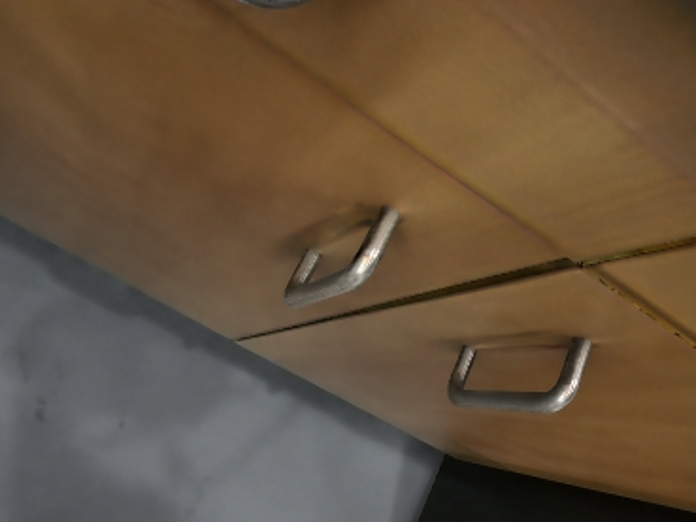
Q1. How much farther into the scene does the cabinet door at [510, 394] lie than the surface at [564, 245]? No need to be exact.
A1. 4 inches

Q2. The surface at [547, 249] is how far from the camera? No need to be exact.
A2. 9 inches

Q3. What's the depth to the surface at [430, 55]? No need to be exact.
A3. 6 inches

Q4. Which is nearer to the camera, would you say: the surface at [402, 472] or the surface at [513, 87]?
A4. The surface at [513, 87]

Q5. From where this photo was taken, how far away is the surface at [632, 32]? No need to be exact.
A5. 5 inches

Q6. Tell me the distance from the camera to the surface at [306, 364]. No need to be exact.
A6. 27 inches

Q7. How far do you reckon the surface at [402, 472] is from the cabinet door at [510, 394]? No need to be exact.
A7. 26 inches

